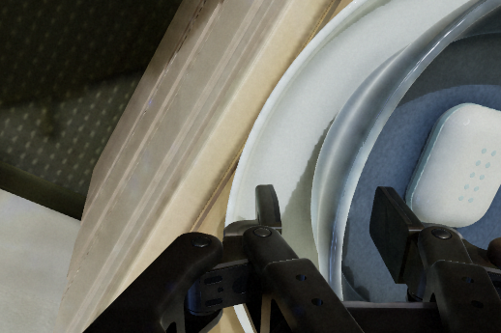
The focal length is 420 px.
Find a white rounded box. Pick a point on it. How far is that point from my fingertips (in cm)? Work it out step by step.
Where the fingertips would meet: at (321, 205), depth ≈ 17.1 cm
White rounded box: at (447, 185), depth ≈ 19.6 cm
Ahead = object depth - fingertip depth = 19.6 - 17.1 = 2.5 cm
Right of the fingertips ≈ 6.4 cm
Down from the fingertips ≈ -0.9 cm
Total distance = √(ahead² + right² + down²) = √(2.5² + 6.4² + (-0.9)²) = 6.9 cm
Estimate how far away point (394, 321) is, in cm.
9.3
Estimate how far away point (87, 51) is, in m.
0.821
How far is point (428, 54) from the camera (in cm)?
13.0
